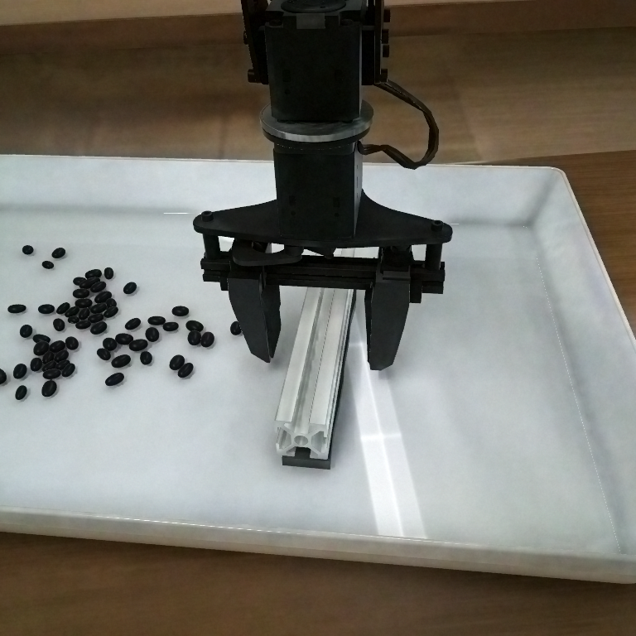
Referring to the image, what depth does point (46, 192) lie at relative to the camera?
415 millimetres

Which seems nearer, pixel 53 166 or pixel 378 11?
pixel 378 11

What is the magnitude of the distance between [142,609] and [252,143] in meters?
0.33

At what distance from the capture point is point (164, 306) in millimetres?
334

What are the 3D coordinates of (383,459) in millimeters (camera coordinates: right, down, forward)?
(26, 56, 254)

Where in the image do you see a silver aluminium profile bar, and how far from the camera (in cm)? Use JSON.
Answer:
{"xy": [330, 321], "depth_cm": 28.1}

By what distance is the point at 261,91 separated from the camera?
451 millimetres

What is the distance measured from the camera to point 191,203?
0.41 metres

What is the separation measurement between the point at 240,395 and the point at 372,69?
5.71 inches

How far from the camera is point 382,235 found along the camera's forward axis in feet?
0.80

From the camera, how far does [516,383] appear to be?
285 mm

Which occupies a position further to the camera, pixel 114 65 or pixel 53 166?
pixel 114 65

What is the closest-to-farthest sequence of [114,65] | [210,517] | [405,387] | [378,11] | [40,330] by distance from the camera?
[378,11] < [210,517] < [405,387] < [40,330] < [114,65]

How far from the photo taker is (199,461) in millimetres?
255

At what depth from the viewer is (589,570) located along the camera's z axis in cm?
18.8

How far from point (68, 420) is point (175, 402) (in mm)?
45

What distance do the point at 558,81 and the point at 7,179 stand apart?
15.21 inches

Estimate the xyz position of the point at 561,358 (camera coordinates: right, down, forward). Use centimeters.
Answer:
(11.2, 1.9, 29.6)
